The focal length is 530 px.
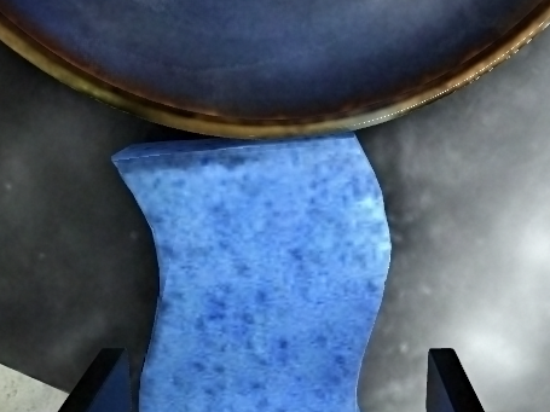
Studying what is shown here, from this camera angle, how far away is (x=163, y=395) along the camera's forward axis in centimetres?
17.0

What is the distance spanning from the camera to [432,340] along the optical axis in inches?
7.52

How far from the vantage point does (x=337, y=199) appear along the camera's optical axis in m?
0.15

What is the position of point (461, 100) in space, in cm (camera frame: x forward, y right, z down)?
(16.6, 6.0, -3.4)

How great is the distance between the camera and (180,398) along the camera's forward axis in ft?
0.56

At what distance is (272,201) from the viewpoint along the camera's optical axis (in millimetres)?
151

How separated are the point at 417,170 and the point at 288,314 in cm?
6.3

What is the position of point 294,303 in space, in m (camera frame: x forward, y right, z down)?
(0.159, 0.006, 0.029)

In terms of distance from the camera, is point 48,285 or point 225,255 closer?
point 225,255

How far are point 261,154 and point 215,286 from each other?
4.2cm

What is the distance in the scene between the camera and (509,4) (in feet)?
0.47

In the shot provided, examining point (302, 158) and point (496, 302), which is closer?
point (302, 158)

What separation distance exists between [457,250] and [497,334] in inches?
1.42

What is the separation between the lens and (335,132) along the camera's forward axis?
151mm

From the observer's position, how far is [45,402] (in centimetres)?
38.0

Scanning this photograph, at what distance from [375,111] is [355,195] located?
0.02 meters
